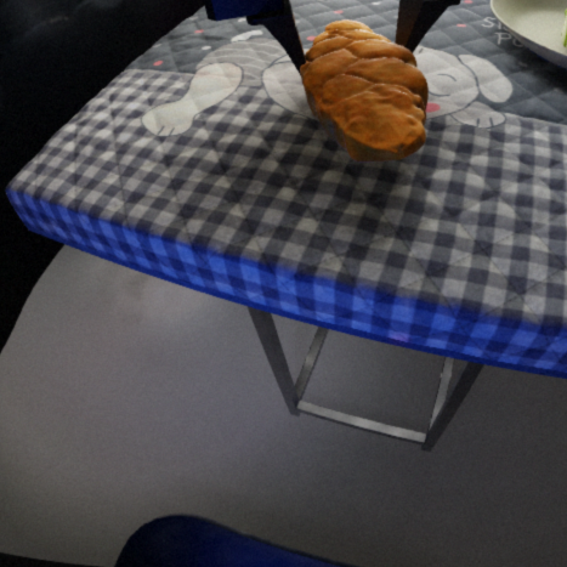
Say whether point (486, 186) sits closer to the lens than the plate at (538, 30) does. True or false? True
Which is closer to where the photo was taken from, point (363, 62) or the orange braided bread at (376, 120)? The orange braided bread at (376, 120)
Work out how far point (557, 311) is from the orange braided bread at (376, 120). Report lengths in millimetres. 137 millimeters
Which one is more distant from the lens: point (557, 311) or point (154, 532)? Point (154, 532)
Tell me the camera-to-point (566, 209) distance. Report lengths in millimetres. 229 millimeters
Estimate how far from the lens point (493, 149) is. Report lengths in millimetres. 264 millimeters
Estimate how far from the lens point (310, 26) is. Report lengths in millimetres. 395 millimeters
